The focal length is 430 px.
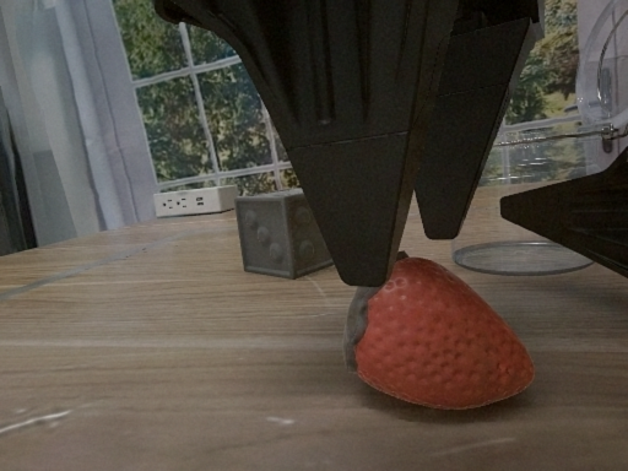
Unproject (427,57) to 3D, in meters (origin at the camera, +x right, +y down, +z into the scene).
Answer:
(0.019, -0.030, 0.074)

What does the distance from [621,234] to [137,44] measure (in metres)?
0.880

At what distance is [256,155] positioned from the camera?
82.6 centimetres

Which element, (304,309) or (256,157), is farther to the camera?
(256,157)

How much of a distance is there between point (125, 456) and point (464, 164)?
0.445 ft

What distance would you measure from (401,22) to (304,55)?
2.3 cm

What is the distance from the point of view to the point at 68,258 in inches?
18.64

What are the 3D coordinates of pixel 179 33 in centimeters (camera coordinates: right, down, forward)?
(-24.9, -37.4, 80.1)

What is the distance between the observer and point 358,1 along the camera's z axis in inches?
3.07

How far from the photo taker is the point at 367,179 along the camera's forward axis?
8.7cm

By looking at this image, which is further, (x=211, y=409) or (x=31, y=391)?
(x=31, y=391)

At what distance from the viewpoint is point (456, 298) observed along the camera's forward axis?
118mm

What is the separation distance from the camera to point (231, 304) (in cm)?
24.1

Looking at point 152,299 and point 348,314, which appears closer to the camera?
point 348,314

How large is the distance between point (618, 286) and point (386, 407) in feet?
0.475

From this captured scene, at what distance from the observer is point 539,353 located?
0.147m

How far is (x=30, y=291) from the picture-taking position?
0.332m
